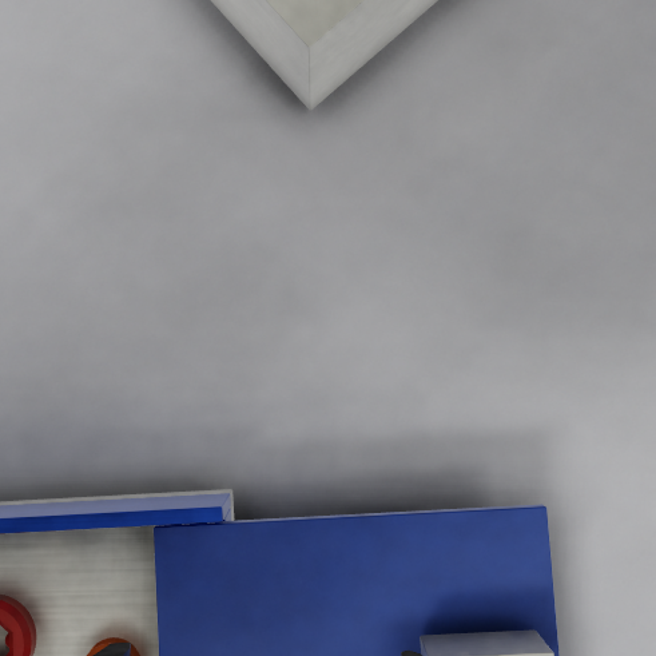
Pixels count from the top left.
(1) Give the depth of point (71, 631) relative to the camera.
Solution: About 20.0cm.
(2) i need the depth for point (342, 378)
Solution: About 20.9cm.
(3) From this vantage point, how far off is point (140, 262)?
Solution: About 20.9cm.
(4) Camera-to-point (119, 177) range?
Solution: About 20.9cm.
